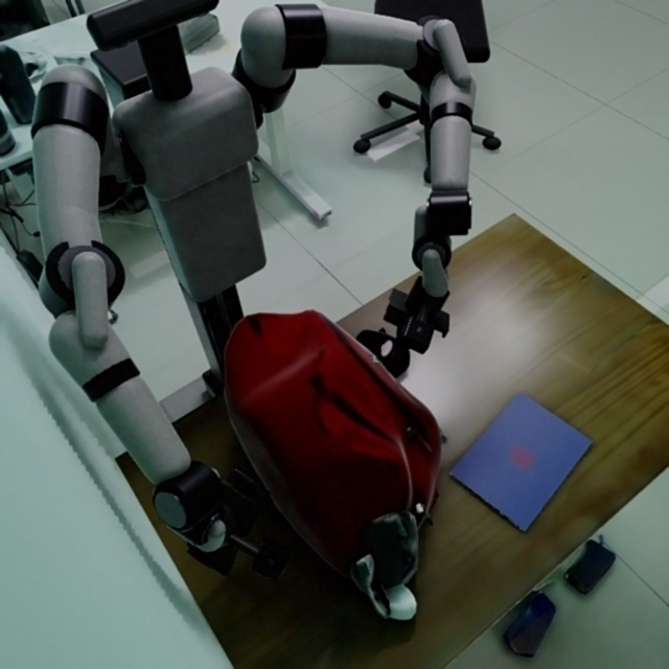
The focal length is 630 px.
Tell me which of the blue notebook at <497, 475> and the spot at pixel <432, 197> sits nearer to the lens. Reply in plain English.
The spot at pixel <432, 197>, by the look of it.
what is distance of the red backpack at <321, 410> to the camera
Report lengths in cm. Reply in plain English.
The depth is 83.5 centimetres.
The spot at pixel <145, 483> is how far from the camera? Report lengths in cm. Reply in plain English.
It's 108.2 centimetres away.
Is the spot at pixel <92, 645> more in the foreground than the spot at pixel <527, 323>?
yep
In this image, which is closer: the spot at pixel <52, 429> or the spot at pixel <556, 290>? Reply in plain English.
Going with the spot at pixel <52, 429>.
